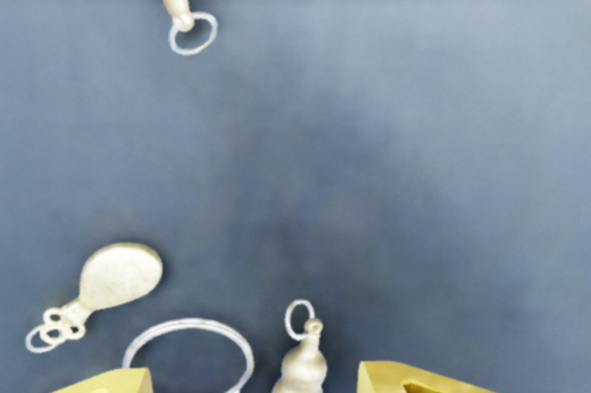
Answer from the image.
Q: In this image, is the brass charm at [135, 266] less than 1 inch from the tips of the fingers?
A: no
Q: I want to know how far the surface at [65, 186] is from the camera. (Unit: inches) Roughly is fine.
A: 5 inches
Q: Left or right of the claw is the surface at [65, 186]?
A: left
